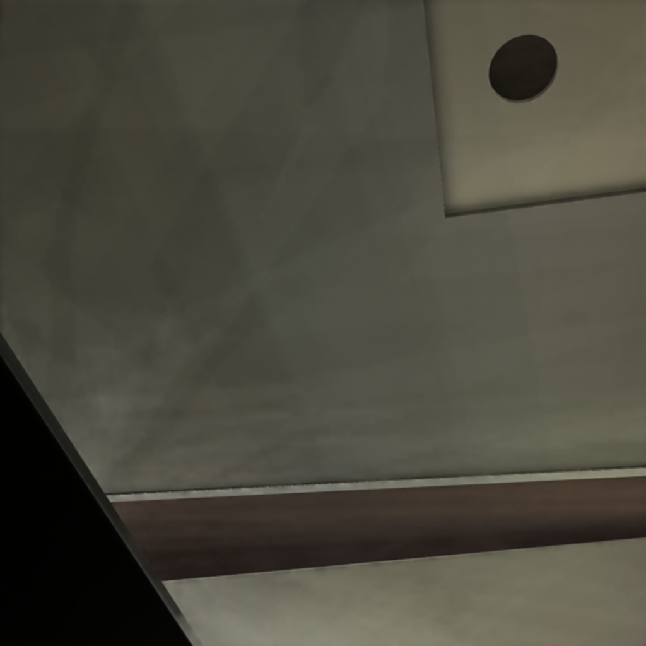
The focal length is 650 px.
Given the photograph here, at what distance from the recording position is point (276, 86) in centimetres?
28.7

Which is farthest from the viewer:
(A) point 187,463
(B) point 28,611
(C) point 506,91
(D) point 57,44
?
(A) point 187,463

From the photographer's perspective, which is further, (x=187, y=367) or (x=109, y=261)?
(x=187, y=367)

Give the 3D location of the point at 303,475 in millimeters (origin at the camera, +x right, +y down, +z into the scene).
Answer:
(-14, 111, 467)

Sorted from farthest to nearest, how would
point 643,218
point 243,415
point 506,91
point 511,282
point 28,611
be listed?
point 243,415
point 506,91
point 511,282
point 643,218
point 28,611

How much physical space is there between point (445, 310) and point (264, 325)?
0.105 meters

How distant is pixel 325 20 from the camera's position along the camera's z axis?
0.879 feet

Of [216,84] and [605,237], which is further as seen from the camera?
[605,237]

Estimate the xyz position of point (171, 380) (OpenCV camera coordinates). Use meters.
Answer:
(-0.097, 0.037, 0.415)

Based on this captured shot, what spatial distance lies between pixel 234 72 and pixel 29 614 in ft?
0.772

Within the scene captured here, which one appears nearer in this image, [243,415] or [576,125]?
[576,125]

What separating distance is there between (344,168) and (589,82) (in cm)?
11.3

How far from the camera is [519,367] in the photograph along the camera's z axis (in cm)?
38.1

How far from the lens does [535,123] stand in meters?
0.292

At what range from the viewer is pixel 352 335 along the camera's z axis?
1.238 feet

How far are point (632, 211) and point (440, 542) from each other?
305 mm

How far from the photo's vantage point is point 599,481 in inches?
17.38

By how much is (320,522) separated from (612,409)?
9.16 inches

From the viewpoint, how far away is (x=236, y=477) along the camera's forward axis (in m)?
0.475

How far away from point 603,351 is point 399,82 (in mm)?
195

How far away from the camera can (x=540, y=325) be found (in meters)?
0.360

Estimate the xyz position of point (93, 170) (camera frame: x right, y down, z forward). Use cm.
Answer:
(-11.5, -7.6, 32.3)

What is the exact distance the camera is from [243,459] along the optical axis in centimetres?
46.1
